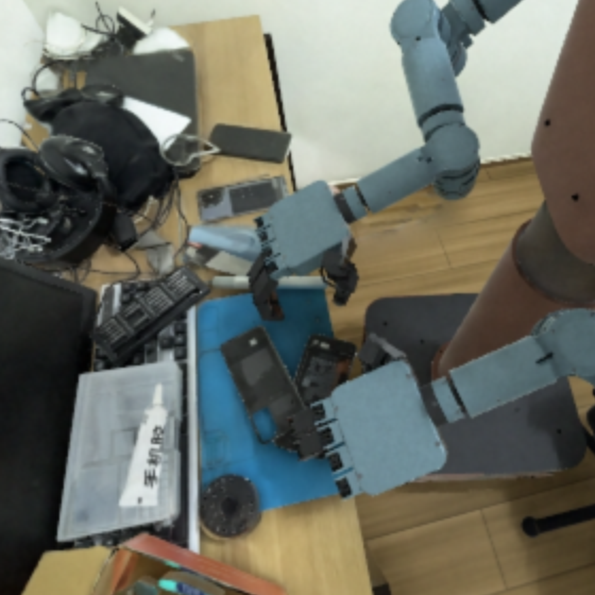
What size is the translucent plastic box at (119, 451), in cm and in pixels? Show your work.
Physical size ≈ 18.1 cm
Endpoints: (118, 528), (122, 367)
Apparent size = √((122 - 118)² + (528 - 367)²) = 161 px
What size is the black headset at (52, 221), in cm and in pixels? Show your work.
Physical size ≈ 20.5 cm
Endpoints: (50, 138), (54, 269)
Apparent size = √((54 - 50)² + (269 - 138)²) = 131 px
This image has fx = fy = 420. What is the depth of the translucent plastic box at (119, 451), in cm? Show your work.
Distance from the camera = focal length × physical size / apparent size = 420 × 18.1 / 161 = 47.2 cm
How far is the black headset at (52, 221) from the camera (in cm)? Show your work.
Distance from the camera = focal length × physical size / apparent size = 420 × 20.5 / 131 = 65.7 cm
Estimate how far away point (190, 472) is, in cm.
52.5
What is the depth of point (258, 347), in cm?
61.7
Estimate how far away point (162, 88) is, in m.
0.845
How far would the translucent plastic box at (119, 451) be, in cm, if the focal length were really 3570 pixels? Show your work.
Distance from the camera = focal length × physical size / apparent size = 3570 × 18.1 / 161 = 401.3 cm
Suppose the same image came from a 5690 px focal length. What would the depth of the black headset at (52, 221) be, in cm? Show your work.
Distance from the camera = focal length × physical size / apparent size = 5690 × 20.5 / 131 = 890.4 cm
